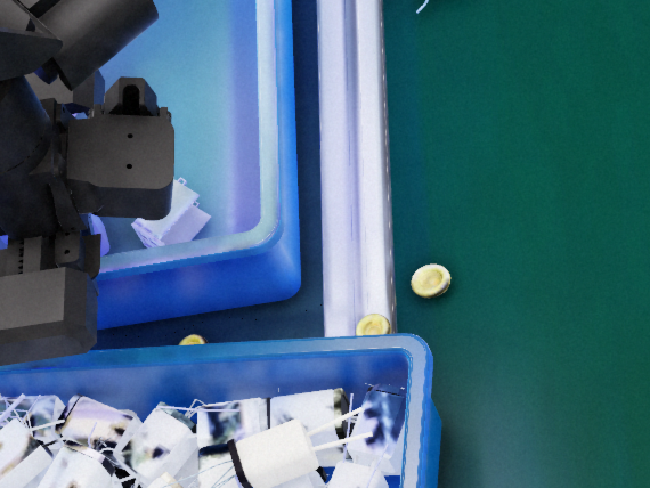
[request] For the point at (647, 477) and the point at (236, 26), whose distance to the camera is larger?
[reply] The point at (236, 26)
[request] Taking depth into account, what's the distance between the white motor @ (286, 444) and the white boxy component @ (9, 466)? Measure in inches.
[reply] 6.4 in
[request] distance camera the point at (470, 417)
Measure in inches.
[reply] 47.4 in
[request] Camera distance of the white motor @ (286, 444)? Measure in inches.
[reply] 44.6 in
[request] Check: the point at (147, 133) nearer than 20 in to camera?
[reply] No
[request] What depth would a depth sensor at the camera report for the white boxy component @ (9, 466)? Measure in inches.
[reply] 46.1 in
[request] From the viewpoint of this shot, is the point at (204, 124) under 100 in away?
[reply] Yes
